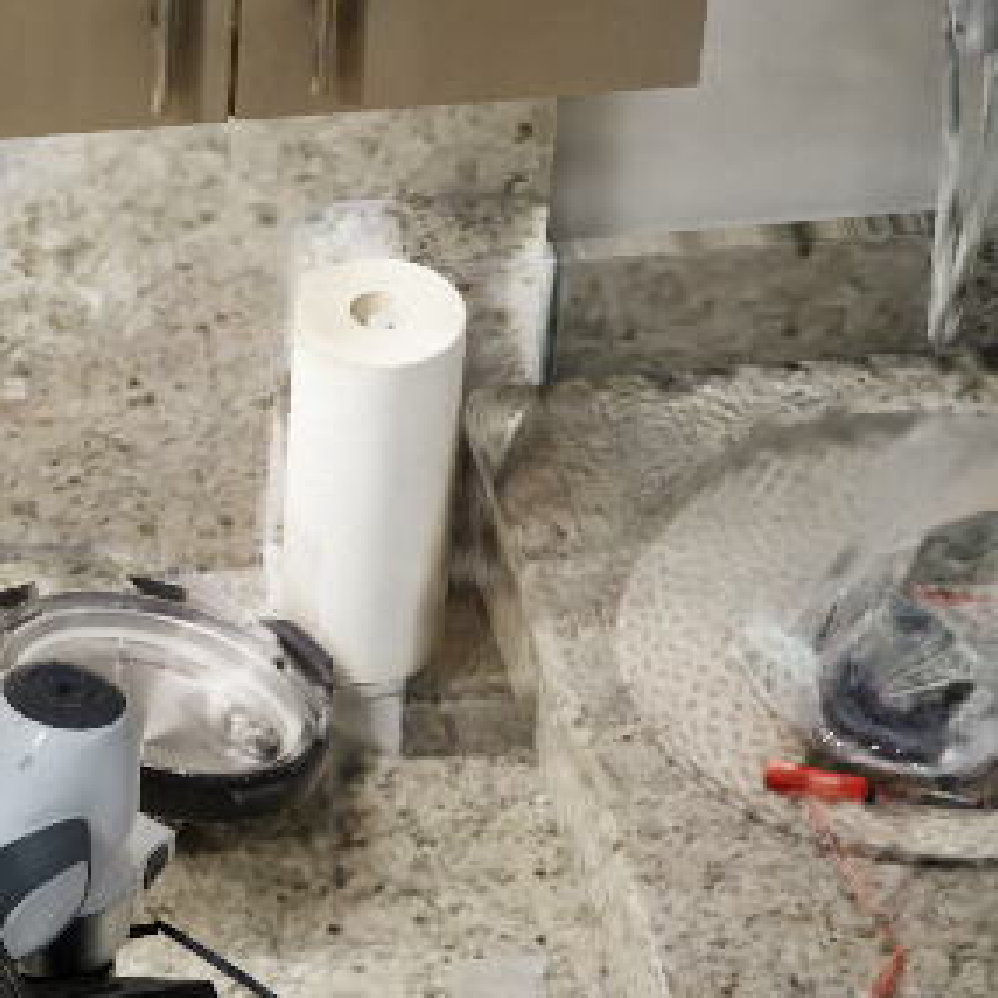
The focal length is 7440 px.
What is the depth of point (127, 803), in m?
4.017
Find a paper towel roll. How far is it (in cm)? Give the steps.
Location: (358, 383)
Edge pixels: (361, 682), (383, 259)
Size in pixels = sqrt((383 - 361)**2 + (682 - 259)**2) = 424 px
True size ~ 28.7 cm
Distance = focal length * true size / size in pixels = 7440 * 28.7 / 424 = 503.6 cm
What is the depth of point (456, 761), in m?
4.812
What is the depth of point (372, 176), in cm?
476.6
